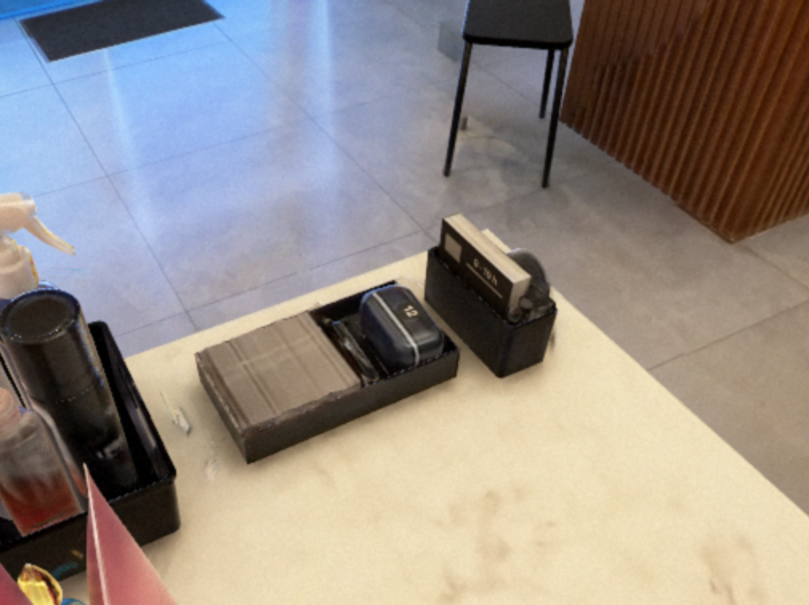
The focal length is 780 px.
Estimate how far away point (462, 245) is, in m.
0.583
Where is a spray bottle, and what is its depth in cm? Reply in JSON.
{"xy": [23, 455], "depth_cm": 41.3}
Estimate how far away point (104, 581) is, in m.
0.268
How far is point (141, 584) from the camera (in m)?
0.296
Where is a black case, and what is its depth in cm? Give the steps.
Pixel: (399, 348)
Edges: (369, 347), (426, 309)
Apparent size = √((426 − 369)² + (347 − 309)²) = 69 px
True size ≈ 5.1 cm
Depth = focal length × true size ÷ apparent size = 780 × 5.1 ÷ 69 = 57.7 cm
